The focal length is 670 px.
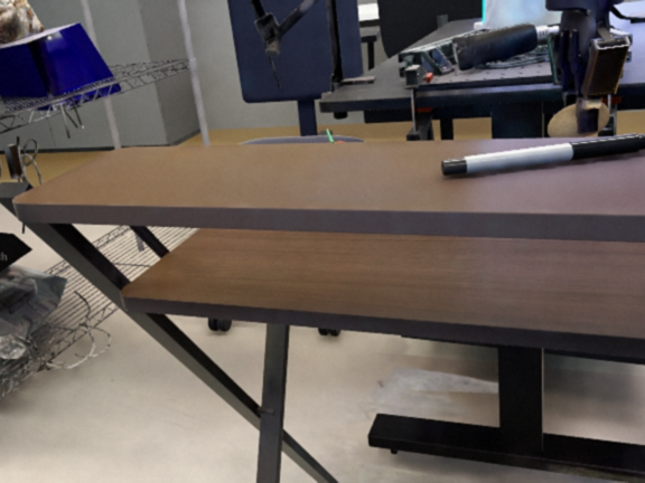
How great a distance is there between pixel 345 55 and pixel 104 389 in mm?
1194

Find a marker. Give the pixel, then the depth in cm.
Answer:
[511,157], 42.2 cm

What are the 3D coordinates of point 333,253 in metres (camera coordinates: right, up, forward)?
(0.010, -0.012, 0.656)

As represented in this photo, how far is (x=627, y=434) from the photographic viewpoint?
1.402 m

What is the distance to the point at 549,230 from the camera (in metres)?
0.361

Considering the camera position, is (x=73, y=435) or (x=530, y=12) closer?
(x=530, y=12)

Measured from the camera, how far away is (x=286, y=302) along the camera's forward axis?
569mm

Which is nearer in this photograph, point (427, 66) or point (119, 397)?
point (427, 66)

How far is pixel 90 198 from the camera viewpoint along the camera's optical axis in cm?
47.3

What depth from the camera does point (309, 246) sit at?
67.7cm

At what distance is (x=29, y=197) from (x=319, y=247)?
28.5 centimetres

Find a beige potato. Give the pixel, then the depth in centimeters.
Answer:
(560,128), 72.1 centimeters

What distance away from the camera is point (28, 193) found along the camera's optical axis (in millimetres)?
501

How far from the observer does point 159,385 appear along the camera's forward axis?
1.754m

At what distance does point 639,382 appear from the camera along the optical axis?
155.4cm

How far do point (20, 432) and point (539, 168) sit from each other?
158.1cm

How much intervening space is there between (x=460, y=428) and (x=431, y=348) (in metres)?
0.439

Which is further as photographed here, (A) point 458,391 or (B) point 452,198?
(A) point 458,391

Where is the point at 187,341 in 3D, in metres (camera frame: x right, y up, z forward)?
(-0.152, -0.113, 0.746)
